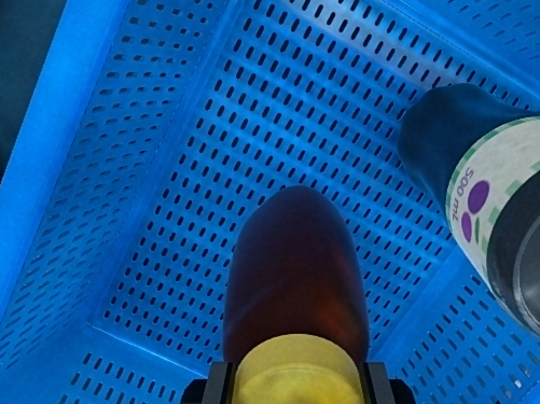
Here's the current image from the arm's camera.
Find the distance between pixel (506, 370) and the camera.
0.264 m
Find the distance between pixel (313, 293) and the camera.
0.174 m
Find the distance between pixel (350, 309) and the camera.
0.178 m
